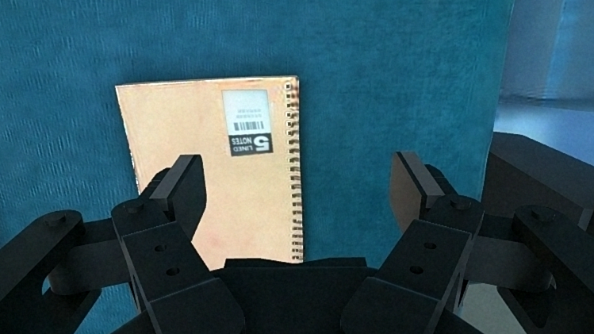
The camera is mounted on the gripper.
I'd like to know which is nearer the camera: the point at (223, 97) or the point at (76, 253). the point at (76, 253)
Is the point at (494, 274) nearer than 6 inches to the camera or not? yep
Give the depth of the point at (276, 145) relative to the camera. approximately 14.3 inches
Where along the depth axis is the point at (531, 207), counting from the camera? approximately 4.2 inches
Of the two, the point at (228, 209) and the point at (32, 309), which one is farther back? the point at (228, 209)
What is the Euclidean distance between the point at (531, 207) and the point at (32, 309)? approximately 4.7 inches
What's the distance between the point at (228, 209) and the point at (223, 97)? approximately 4.1 inches
